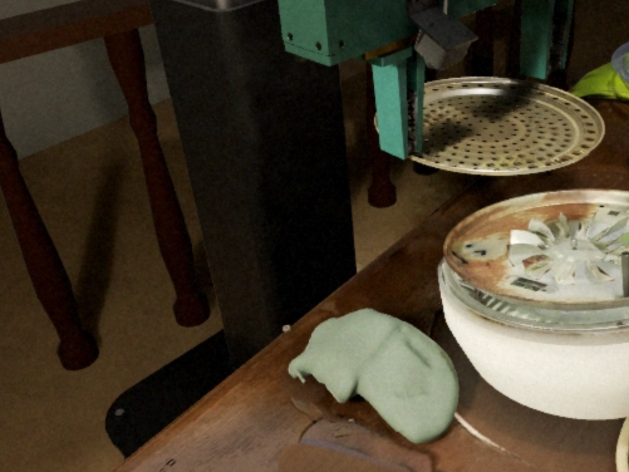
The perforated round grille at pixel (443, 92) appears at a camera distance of 578 mm.
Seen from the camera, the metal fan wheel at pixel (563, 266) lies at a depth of 462 mm.
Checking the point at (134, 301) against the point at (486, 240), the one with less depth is the point at (486, 240).
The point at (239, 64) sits 616 mm from the camera.
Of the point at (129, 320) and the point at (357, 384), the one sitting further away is the point at (129, 320).
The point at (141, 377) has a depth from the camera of 1625 mm.
